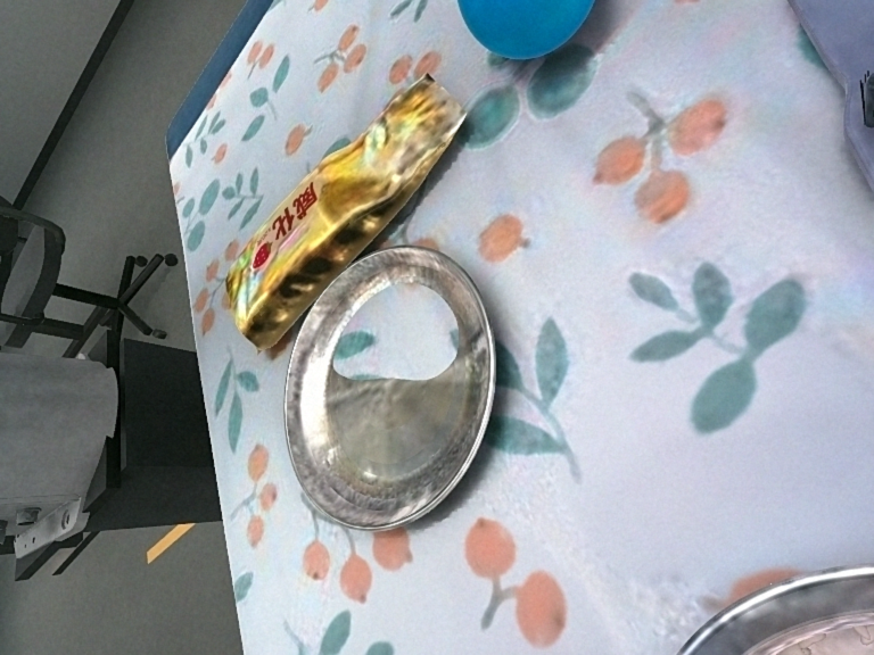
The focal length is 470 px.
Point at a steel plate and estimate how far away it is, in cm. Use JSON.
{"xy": [380, 447], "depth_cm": 23.4}
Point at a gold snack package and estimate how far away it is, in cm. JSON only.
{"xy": [258, 303], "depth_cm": 27.7}
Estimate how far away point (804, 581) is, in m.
0.102
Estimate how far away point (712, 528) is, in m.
0.146
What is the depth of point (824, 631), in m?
0.105
